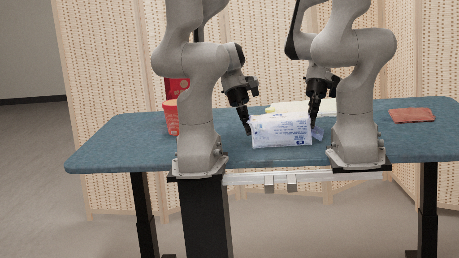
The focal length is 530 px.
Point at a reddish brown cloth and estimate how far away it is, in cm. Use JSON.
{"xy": [422, 112], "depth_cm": 204.8}
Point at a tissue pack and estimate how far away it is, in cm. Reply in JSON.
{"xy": [288, 135], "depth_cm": 181.3}
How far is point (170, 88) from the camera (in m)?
2.218
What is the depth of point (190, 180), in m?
1.602
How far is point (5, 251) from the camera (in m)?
2.859
